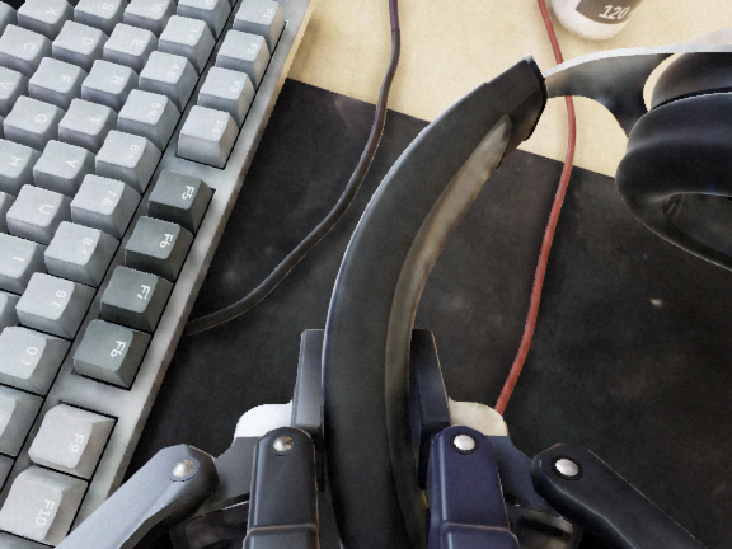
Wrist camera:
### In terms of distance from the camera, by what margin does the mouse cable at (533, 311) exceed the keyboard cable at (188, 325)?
39 mm

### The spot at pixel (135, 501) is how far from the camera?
94 mm

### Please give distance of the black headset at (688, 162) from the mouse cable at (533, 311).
100 mm

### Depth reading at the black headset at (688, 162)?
140 mm

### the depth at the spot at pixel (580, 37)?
295 mm

